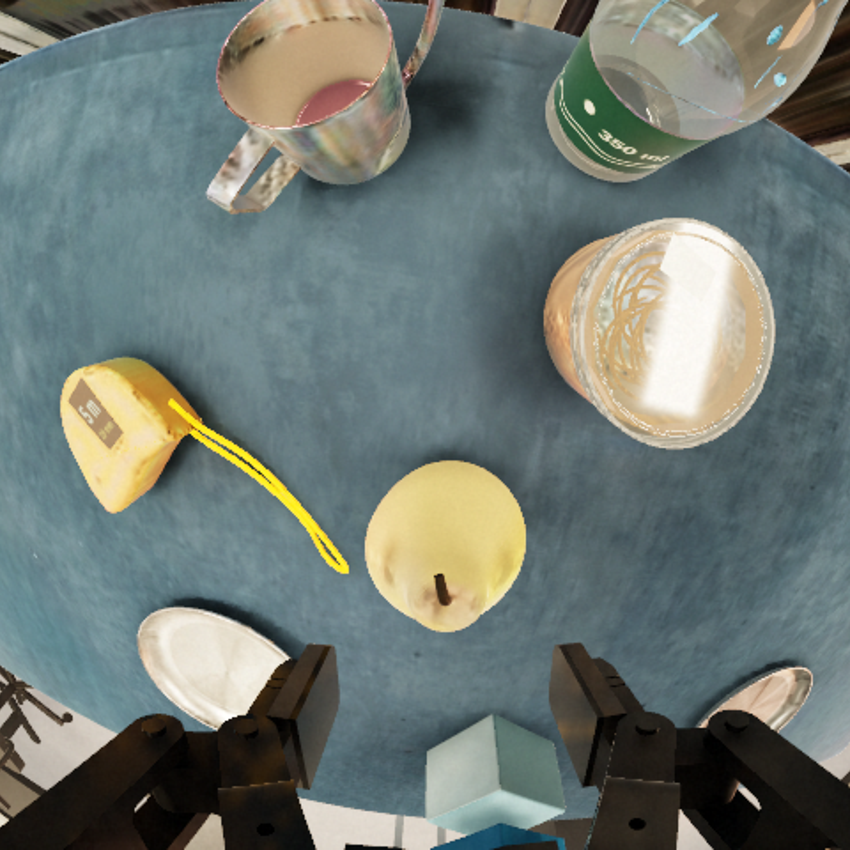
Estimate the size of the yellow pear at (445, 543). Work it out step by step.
Real span ≈ 6.6 cm
Edges: (388, 601), (504, 485)
Span in the image = √((504 - 388)² + (601 - 485)²) = 164 px
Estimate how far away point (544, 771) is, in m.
0.246
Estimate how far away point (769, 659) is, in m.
0.266
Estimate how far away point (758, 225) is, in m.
0.180
